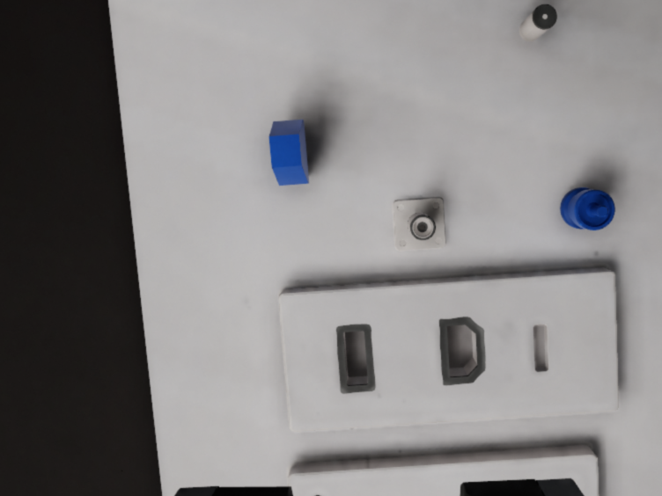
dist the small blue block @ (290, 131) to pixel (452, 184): 6.1 cm
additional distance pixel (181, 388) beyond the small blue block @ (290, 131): 3.6 cm
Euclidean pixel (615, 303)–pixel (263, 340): 12.4 cm
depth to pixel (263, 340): 23.5 cm
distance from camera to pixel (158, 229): 23.3 cm
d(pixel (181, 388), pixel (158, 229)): 5.8 cm
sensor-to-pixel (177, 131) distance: 22.8 cm
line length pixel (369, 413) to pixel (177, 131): 11.9 cm
